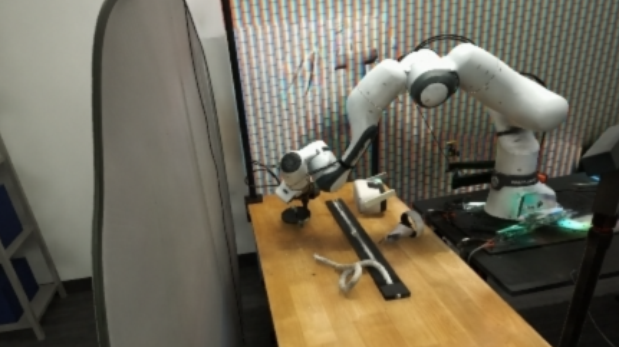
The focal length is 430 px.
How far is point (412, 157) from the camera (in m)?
2.21
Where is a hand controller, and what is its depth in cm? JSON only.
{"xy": [404, 230], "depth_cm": 143.5}
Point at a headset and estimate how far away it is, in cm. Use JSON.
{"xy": [369, 202], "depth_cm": 159.2}
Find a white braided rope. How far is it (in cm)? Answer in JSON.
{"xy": [351, 267], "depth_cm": 126.2}
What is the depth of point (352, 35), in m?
1.93
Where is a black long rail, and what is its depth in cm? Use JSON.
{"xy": [349, 220], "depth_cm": 159.6}
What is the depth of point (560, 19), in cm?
201.7
